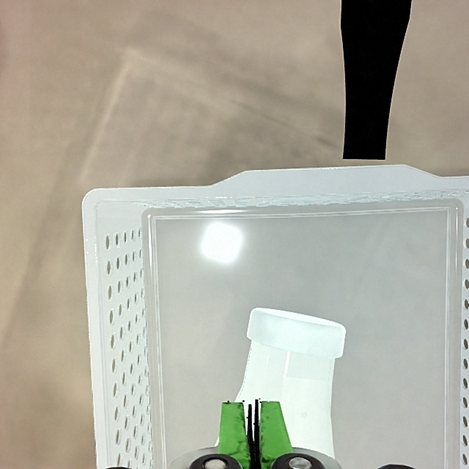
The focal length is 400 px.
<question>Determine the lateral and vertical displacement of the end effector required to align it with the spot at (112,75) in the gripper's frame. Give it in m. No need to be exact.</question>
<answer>0.08 m left, 0.16 m up.</answer>
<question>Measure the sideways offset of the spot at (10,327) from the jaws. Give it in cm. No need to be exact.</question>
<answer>15 cm left.</answer>
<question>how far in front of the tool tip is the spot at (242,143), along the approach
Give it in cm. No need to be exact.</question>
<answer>About 11 cm.</answer>
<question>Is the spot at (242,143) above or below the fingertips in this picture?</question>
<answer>Above.</answer>
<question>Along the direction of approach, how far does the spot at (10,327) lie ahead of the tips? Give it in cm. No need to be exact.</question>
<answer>About 13 cm.</answer>
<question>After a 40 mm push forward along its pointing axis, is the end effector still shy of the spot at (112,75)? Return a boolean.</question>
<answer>True</answer>
